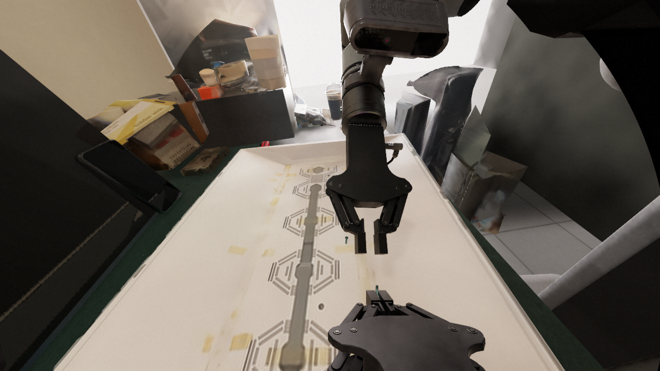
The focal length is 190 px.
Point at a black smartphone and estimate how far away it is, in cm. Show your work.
Position in the image: (128, 164)
Opposite edges: (120, 188), (140, 159)
Size in the image = sqrt((140 - 120)**2 + (188 - 159)**2) = 35 px
Physical size ~ 7.3 cm
Distance from the camera = focal length * physical size / size in the image = 190 * 7.3 / 35 = 39.6 cm
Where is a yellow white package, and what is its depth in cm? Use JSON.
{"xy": [154, 110], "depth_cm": 53.7}
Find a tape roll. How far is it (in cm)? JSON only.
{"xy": [235, 69], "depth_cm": 56.5}
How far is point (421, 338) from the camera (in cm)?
10.7
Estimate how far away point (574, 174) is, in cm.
114.7
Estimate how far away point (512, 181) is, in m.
1.02
